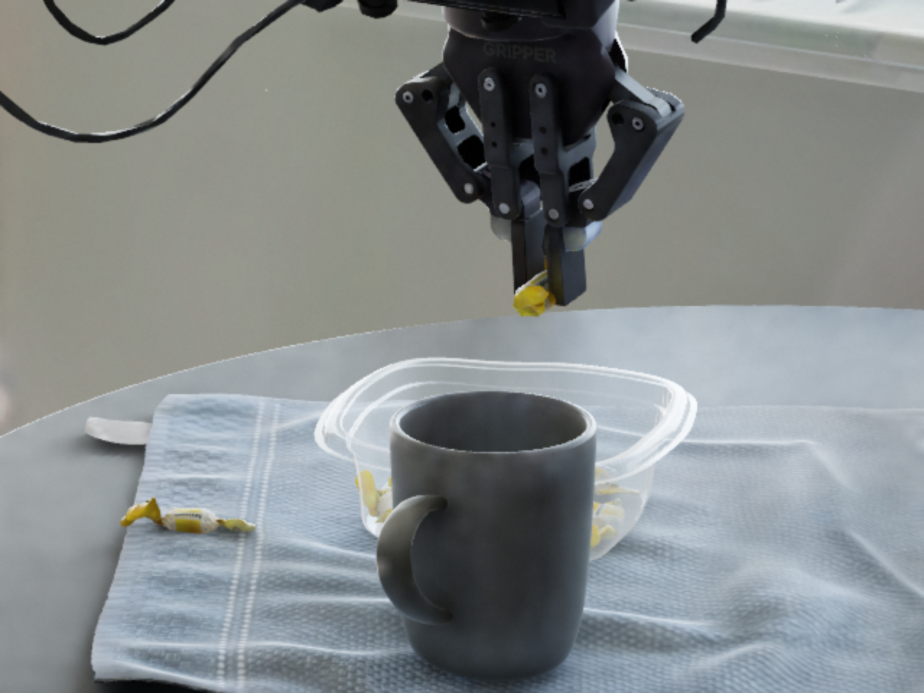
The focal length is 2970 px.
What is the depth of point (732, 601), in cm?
134.6
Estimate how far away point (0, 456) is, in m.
1.54
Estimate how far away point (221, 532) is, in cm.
142.6
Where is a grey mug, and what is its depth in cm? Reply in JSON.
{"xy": [468, 542], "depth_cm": 123.9}
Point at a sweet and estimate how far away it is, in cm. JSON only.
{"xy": [540, 299], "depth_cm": 126.8}
